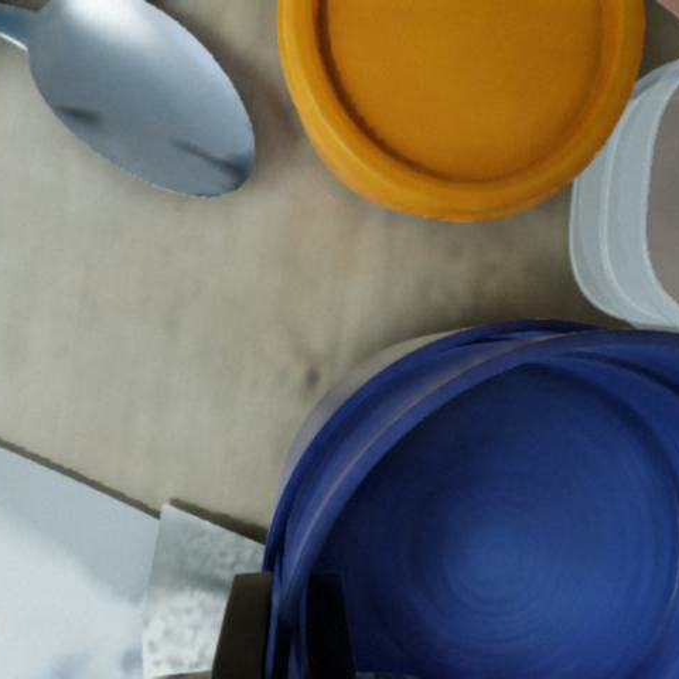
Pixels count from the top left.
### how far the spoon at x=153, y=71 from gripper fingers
Around 12.9 centimetres

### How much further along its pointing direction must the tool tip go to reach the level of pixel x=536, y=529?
Around 3.3 centimetres

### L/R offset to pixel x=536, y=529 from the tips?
5.6 centimetres right

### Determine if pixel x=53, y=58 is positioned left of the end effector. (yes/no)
Yes

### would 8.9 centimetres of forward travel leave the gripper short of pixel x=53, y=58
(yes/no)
No

